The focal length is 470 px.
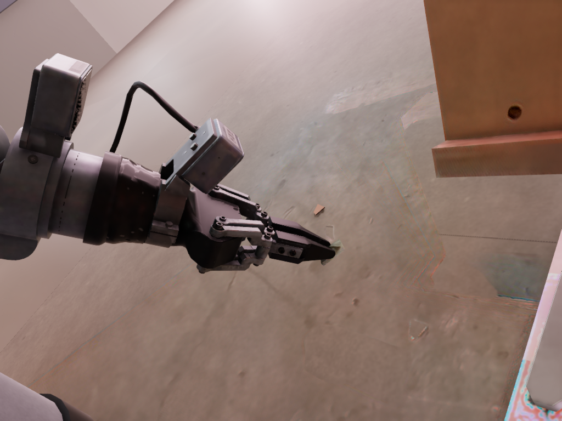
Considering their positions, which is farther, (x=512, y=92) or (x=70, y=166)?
(x=70, y=166)

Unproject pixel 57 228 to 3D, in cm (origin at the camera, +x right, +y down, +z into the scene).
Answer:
(-15.2, 1.2, 32.0)

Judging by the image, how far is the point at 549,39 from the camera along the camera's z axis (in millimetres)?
268

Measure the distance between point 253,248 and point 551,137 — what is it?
0.716ft

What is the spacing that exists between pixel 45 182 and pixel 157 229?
7.7 centimetres

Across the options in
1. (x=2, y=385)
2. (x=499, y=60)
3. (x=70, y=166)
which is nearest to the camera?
(x=499, y=60)

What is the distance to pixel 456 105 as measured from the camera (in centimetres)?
32.0

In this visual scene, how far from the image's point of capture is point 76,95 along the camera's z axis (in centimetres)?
28.7

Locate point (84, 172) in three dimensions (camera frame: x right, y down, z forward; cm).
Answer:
(-13.2, -2.5, 31.6)

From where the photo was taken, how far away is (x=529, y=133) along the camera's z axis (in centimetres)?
29.2

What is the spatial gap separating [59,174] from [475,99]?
276mm

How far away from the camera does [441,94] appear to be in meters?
0.32

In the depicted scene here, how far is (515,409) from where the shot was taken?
0.28 m

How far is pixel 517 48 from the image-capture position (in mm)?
281

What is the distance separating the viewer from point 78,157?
0.32 metres

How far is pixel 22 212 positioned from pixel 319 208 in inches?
14.95

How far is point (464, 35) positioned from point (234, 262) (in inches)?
8.79

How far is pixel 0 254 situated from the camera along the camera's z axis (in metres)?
0.33

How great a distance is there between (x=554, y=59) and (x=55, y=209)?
320 millimetres

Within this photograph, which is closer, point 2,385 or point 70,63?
point 70,63

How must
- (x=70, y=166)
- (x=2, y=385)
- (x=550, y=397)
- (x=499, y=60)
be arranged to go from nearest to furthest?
(x=550, y=397), (x=499, y=60), (x=70, y=166), (x=2, y=385)

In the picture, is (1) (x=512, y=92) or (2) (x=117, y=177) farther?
(2) (x=117, y=177)

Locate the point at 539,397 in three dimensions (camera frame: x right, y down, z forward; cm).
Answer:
(15.0, 10.9, 27.2)
